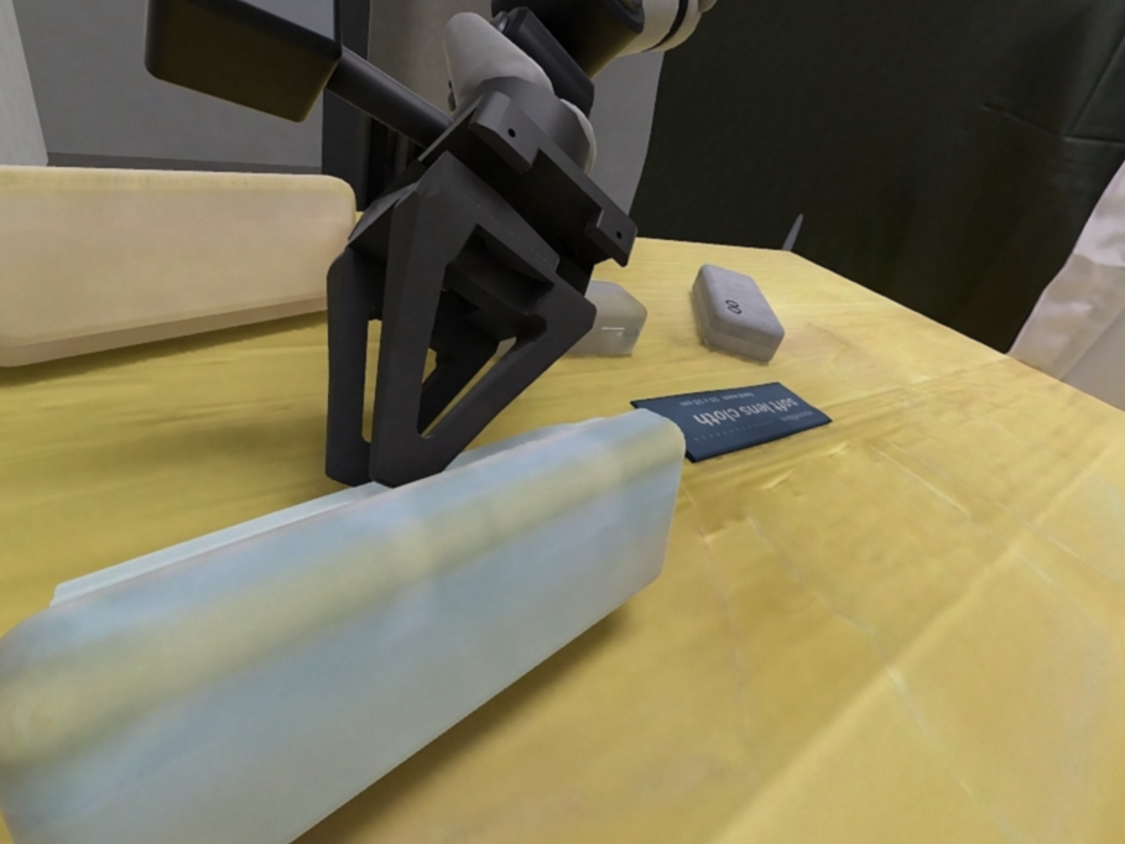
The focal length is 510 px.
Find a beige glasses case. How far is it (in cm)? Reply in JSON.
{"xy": [137, 259], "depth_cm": 22.4}
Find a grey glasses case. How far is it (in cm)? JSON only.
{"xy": [725, 301], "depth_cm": 45.4}
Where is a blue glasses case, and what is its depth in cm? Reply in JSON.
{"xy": [98, 787], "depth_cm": 7.1}
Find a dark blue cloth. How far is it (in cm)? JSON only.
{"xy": [746, 422], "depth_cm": 34.2}
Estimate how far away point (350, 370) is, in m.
0.168
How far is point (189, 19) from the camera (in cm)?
12.4
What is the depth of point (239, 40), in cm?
13.2
